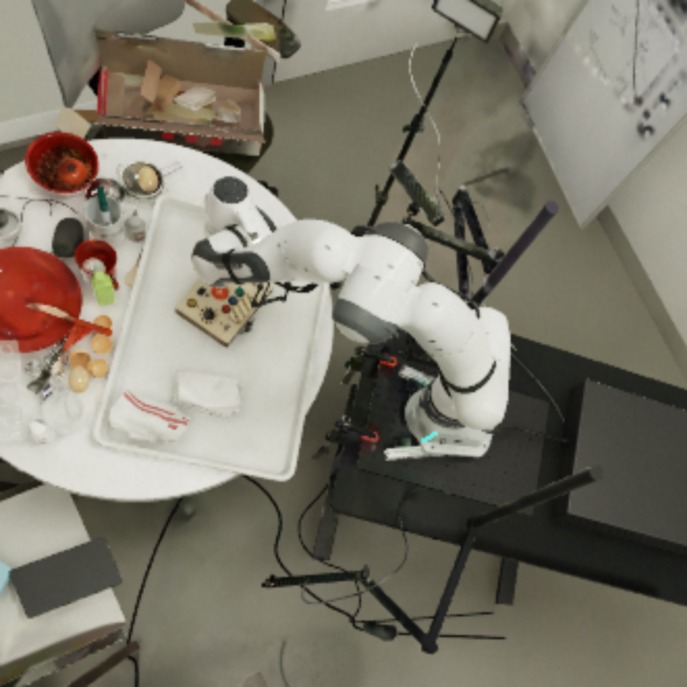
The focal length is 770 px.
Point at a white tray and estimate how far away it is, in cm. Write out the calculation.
Pixel: (283, 343)
Endpoints: (124, 316), (313, 363)
Apparent span = √((313 − 124)² + (363 − 316)²) = 195 px
True span ≈ 44.7 cm
Distance = focal length × true span ÷ apparent span = 770 × 44.7 ÷ 195 = 176.5 cm
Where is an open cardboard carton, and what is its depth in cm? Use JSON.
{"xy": [231, 133], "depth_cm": 211.8}
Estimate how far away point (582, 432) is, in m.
1.924
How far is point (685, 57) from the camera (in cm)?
244.0
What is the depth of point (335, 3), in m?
2.687
